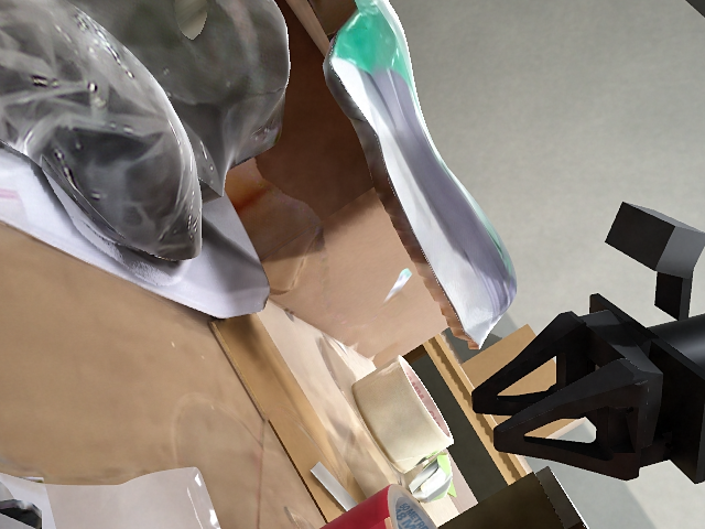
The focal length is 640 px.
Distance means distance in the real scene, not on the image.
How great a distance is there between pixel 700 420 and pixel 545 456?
0.257 feet

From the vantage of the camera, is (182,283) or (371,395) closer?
(182,283)

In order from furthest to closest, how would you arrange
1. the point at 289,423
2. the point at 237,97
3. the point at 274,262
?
the point at 274,262, the point at 289,423, the point at 237,97

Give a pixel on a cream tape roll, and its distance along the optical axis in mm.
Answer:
(412, 423), 528 mm

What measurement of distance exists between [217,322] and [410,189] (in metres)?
0.128

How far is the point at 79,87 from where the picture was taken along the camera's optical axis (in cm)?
23.6

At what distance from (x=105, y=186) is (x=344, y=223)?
0.678 feet

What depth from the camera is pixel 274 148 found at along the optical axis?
1.474 feet

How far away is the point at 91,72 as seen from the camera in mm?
236

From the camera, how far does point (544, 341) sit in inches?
14.68

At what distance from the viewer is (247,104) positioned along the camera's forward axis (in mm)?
314

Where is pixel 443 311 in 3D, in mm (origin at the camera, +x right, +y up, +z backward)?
(54, -28, -383)

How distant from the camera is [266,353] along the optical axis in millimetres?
398

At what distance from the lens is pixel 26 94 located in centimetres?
22.2

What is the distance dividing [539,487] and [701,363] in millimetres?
184

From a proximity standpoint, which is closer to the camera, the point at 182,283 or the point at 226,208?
the point at 182,283

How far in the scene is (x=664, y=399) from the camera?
13.80 inches

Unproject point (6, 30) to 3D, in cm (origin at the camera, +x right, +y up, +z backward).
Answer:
(-11.8, 8.0, -21.6)
